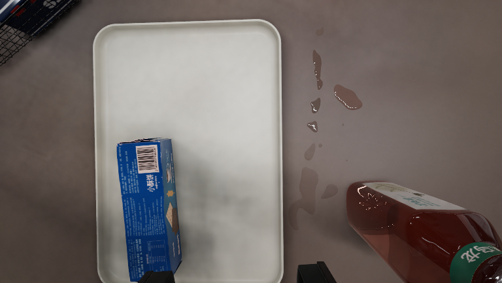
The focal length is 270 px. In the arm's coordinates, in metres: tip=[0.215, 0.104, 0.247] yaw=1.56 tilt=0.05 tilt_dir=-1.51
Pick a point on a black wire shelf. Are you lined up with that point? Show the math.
Black wire shelf: at (16, 12)
Going straight down, the gripper lands at: (253, 196)
Error right in the image ≈ -0.273 m
Error up in the image ≈ 0.256 m
Image right, in the arm's axes = (cos(yaw), sin(yaw)) = (cos(1.56), sin(1.56)) = (0.011, 1.000)
Image up, in the arm's axes = (-sin(yaw), cos(yaw)) = (-1.000, 0.011)
Move = error right × image right + error up × image up = -0.273 × (0.011, 1.000) + 0.256 × (-1.000, 0.011) = (-0.259, -0.270) m
Goal = tip + move = (0.215, 0.104) + (-0.259, -0.270) = (-0.044, -0.166) m
Length of the move = √((-0.259)² + (-0.270)²) = 0.374 m
Lined up (within 0.02 m)? 0.374 ≥ 0.02, so no
